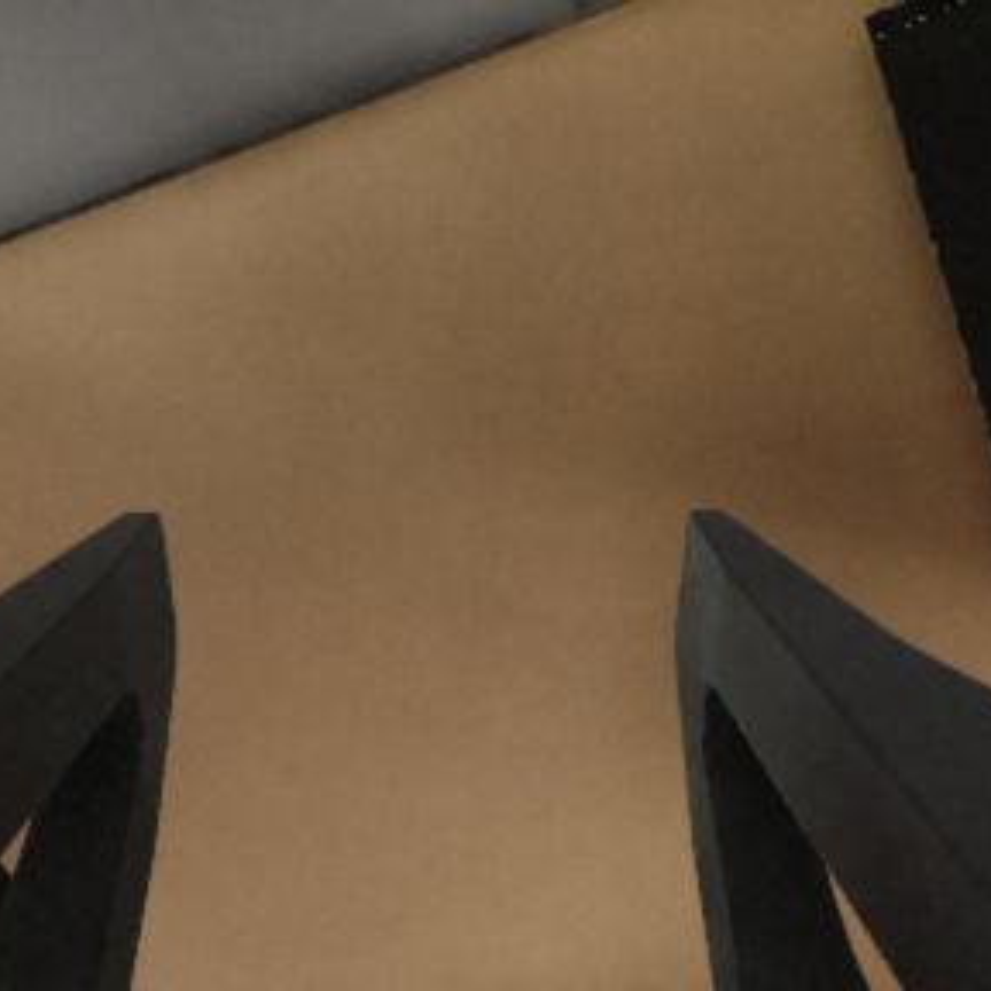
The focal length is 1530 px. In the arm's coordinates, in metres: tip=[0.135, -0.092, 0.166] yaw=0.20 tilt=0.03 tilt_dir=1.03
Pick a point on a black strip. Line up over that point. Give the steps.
Black strip: at (975, 80)
Where the gripper would land: (424, 35)
Gap right in the picture ~ 0.086 m
Gap up in the picture ~ -0.004 m
Picture right, in the arm's axes = (cos(yaw), sin(yaw)) = (cos(0.20), sin(0.20)) = (0.980, 0.199)
Picture up, in the arm's axes = (-sin(yaw), cos(yaw)) = (-0.199, 0.980)
Move = gap right * picture right + gap up * picture up = 0.086 * (0.980, 0.199) + (-0.004) * (-0.199, 0.980) = (0.085, 0.013) m
New position = tip + move = (0.135, -0.092) + (0.085, 0.013) = (0.220, -0.079) m
Length of the move = sqrt(0.085**2 + 0.013**2) = 0.086 m
Lined up before the move (within 0.02 m)? 0.086 >= 0.02, so no
